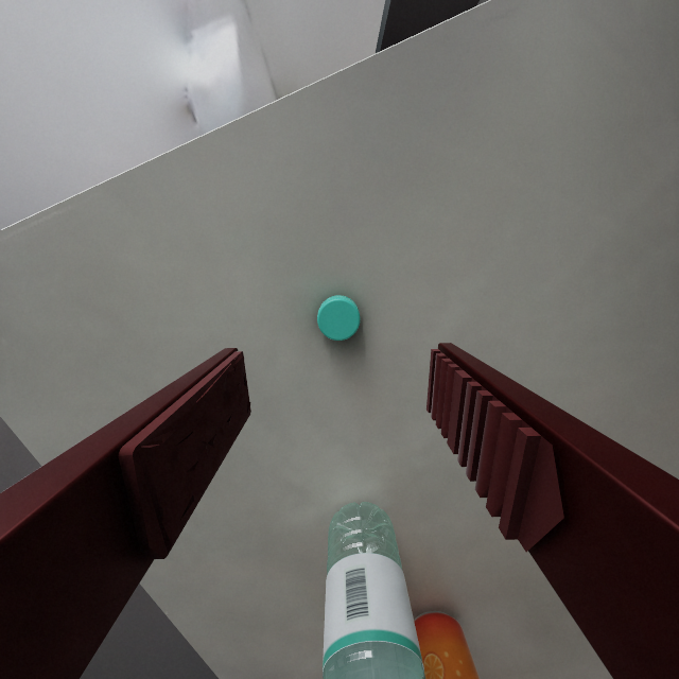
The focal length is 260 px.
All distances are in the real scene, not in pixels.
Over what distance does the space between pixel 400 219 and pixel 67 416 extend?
0.33m

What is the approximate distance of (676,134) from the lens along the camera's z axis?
0.572ft

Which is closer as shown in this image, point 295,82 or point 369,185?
point 369,185

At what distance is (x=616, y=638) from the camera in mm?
28

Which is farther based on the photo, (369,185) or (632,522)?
(369,185)

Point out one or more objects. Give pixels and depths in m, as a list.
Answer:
- clear bottle [357,569]: 0.194 m

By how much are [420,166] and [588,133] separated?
4.45 inches

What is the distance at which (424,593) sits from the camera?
0.29m

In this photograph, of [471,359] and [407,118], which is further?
[407,118]

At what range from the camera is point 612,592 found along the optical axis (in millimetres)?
29

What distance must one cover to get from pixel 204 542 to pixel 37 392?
211 millimetres

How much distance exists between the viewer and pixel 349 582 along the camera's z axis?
0.19 m

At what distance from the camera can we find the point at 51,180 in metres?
0.86

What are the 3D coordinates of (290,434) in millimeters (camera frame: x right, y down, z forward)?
(-45, 87, 236)

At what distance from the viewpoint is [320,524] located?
0.867 feet

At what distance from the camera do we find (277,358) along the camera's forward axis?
216 millimetres

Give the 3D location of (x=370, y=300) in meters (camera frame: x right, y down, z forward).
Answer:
(0.025, -0.030, 0.203)

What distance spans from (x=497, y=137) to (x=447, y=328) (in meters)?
0.13
